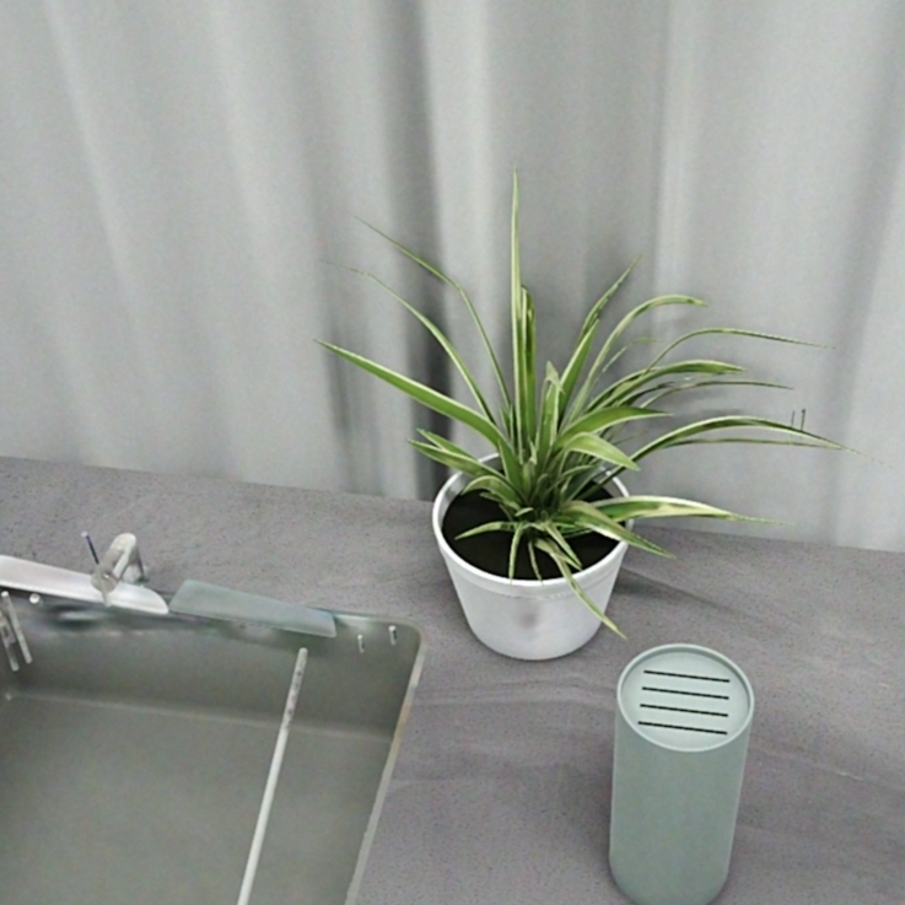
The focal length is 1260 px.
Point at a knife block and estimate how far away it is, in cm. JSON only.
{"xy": [668, 749], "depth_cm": 88.5}
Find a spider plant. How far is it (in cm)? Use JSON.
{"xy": [506, 553], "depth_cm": 118.1}
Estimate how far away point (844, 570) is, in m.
1.31
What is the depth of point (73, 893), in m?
1.26
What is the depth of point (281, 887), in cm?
125.6
